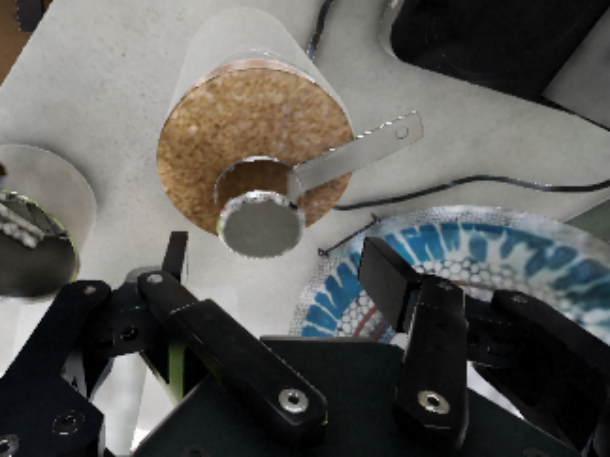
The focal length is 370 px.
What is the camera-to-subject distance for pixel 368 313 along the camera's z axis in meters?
0.53

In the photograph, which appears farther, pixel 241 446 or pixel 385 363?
pixel 385 363

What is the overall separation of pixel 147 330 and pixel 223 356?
0.04m

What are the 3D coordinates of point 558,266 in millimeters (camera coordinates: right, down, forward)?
(241, 35, 459)

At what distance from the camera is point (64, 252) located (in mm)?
435

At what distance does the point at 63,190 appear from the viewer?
13.62 inches

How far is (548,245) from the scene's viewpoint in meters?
0.46

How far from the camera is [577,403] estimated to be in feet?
0.38

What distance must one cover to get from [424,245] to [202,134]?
0.39m

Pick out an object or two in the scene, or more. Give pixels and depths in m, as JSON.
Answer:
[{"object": "silver measuring spoon", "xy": [264, 220], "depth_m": 0.192}]

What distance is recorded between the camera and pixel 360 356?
96mm

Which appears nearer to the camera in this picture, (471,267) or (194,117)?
(194,117)

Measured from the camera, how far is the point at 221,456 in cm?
6.4

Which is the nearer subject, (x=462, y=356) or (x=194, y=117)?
(x=462, y=356)

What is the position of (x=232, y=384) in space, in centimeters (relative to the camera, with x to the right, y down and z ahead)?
(-1.6, 3.0, 7.3)

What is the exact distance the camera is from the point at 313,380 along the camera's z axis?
0.09 m

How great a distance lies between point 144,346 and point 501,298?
107 mm

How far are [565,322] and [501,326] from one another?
0.01 meters
